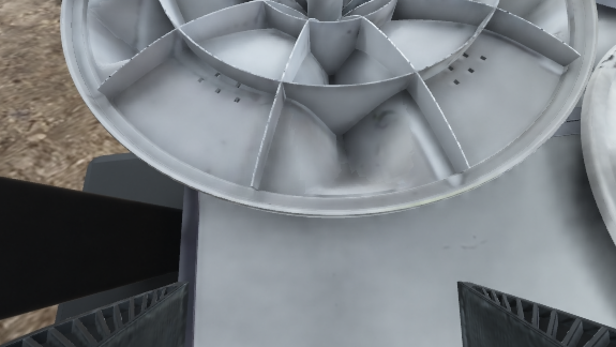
**Not the pixel distance, the real one: how far is the surface at column 588, row 260 from the surface at column 231, row 16 in inches?**
About 10.2 inches

**distance camera the surface at column 455, row 164
In inches, please.**
About 3.5 inches

**How far does the surface at column 34, row 62 lie from the point of view of this shot in inches?**
About 42.6 inches

